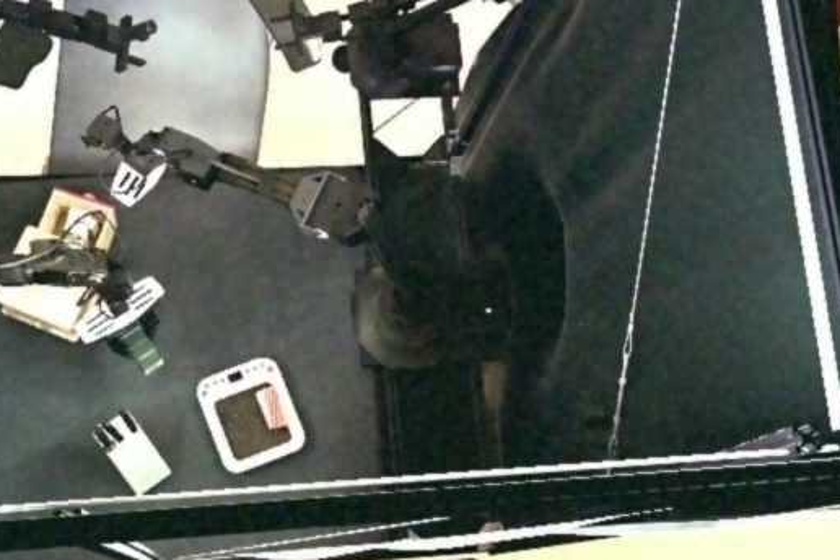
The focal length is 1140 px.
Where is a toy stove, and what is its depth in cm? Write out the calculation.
Position in the image: (236, 401)
Edges: (232, 368), (268, 460)
Size in pixels = √((268 - 232)² + (460 - 368)²) = 99 px
Physical size ≈ 18.3 cm
Distance = focal length × physical size / size in pixels = 1140 × 18.3 / 99 = 210.7 cm
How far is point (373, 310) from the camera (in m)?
2.096
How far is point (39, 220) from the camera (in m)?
2.141
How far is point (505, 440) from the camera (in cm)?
197.1
